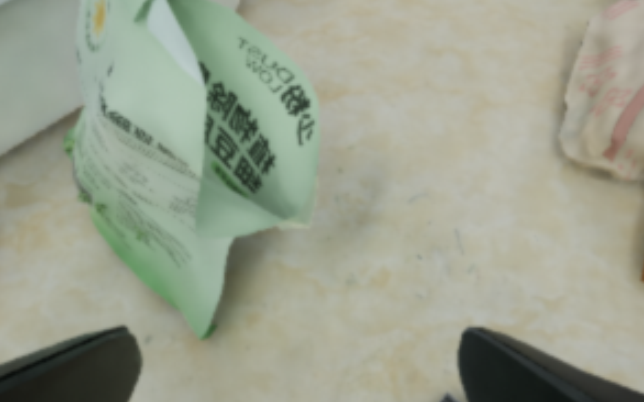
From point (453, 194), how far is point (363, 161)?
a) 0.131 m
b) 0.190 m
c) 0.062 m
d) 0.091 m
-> d
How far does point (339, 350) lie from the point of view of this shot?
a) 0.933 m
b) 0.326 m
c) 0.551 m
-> b
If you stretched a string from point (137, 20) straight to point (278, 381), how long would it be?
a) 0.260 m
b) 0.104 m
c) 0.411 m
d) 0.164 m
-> a
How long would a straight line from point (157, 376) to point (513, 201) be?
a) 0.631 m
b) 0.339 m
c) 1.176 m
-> b
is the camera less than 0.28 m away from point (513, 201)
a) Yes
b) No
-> b
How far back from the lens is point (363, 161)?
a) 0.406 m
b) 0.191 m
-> a
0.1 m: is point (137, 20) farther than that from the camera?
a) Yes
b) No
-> a
